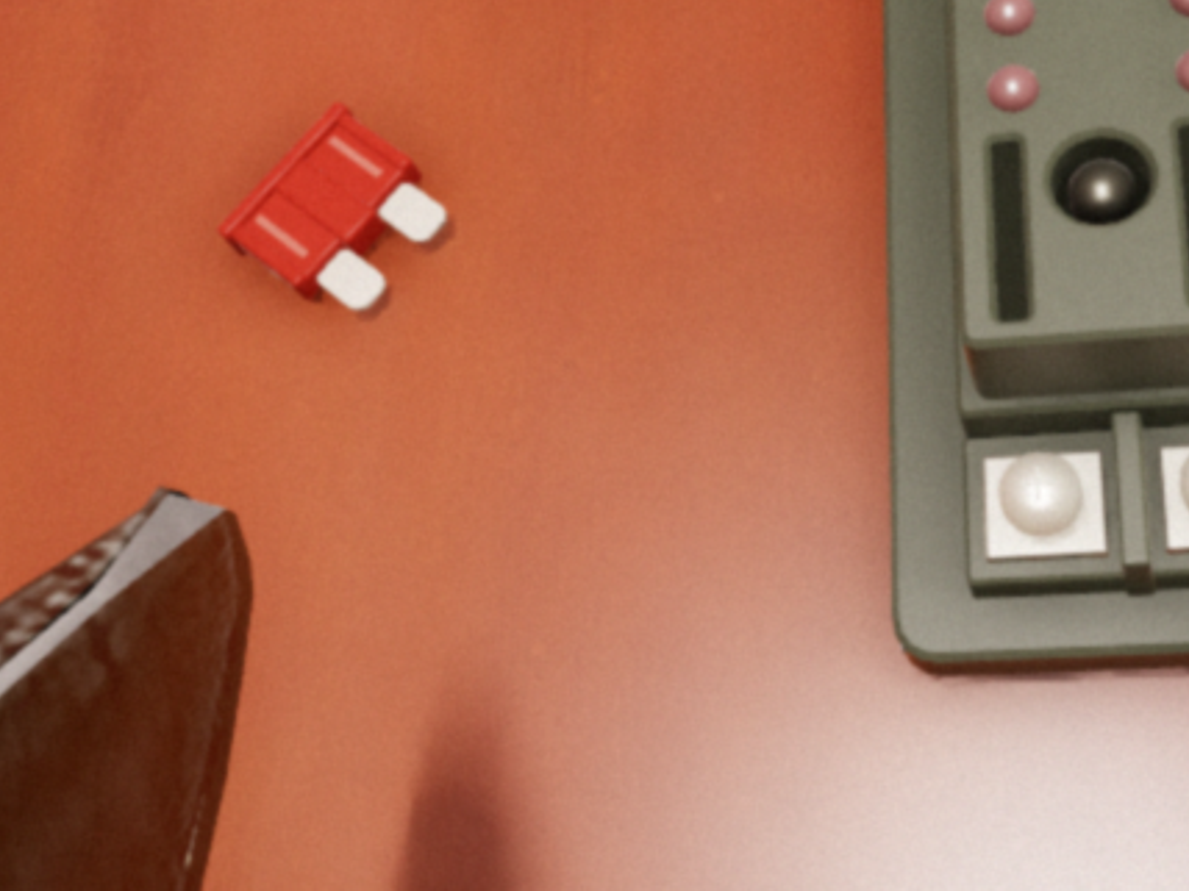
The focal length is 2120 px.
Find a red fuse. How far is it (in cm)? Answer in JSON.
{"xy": [298, 240], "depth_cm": 22.4}
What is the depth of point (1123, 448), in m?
0.181
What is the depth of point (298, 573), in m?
0.211
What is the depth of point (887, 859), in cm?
18.5
